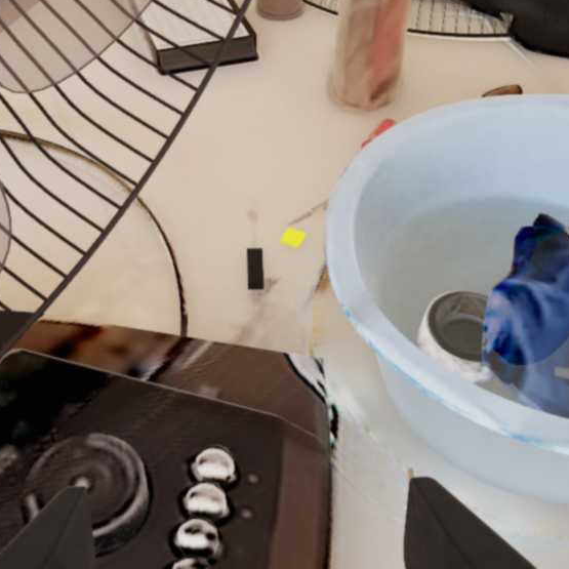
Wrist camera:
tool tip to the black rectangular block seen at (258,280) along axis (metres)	0.403
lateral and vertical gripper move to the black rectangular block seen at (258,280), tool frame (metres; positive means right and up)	[0.018, -0.180]
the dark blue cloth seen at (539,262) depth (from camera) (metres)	0.459
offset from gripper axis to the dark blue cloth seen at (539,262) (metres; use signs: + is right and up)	[0.178, -0.128]
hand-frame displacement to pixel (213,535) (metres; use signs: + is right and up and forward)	[-0.010, -0.185, 0.177]
